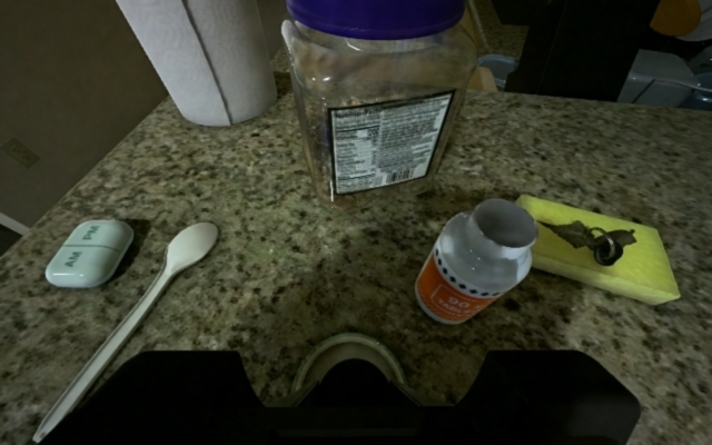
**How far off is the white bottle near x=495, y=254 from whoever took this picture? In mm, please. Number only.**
128

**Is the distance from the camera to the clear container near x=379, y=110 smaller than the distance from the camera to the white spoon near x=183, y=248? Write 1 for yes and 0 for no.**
1

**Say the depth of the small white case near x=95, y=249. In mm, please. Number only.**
209

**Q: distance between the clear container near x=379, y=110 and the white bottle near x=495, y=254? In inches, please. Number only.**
4.5

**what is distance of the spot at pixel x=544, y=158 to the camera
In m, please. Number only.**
0.314

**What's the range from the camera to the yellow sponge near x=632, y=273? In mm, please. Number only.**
208

